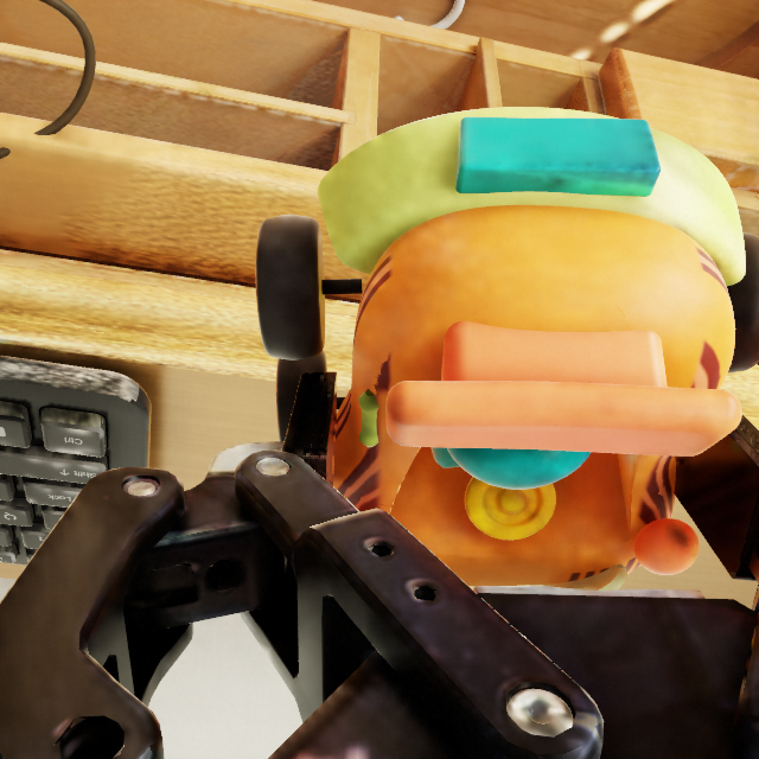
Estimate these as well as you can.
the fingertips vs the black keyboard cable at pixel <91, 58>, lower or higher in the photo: lower
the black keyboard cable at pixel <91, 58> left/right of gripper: left
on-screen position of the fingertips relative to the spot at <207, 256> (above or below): below
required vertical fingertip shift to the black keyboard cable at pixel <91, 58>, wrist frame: 7 cm up
